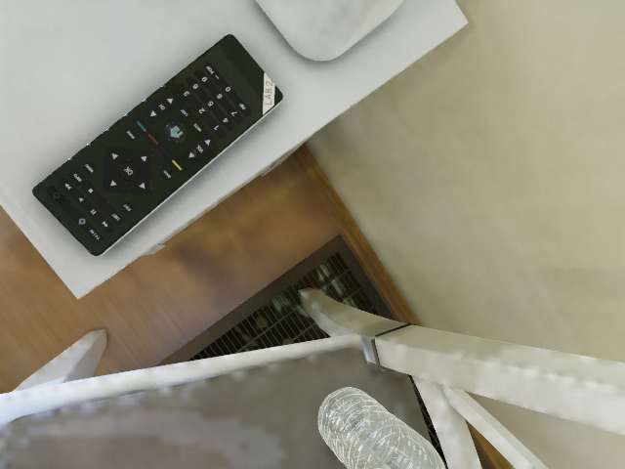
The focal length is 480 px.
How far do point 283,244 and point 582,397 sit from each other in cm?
72.8

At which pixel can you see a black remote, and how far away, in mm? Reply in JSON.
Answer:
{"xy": [141, 184], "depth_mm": 294}

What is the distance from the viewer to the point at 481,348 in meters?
0.411

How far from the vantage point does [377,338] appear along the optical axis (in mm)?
517

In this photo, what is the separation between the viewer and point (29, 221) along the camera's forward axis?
30.2 centimetres

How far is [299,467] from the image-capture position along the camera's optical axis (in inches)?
19.18

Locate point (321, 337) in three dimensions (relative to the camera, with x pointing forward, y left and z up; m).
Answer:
(1.012, -0.020, -0.219)

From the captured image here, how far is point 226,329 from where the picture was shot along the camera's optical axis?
95.5 centimetres

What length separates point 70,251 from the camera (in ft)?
1.000

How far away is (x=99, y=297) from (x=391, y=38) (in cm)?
75.4

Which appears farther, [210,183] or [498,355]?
[498,355]

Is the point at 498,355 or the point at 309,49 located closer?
the point at 309,49

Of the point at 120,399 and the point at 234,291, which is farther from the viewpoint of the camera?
the point at 234,291

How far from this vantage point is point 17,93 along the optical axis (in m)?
0.300

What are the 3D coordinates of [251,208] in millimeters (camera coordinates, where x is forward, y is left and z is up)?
(980, 126, 53)

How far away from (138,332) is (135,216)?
0.690 m

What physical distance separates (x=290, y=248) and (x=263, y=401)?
538 millimetres

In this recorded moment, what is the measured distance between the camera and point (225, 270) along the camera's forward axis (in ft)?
3.157
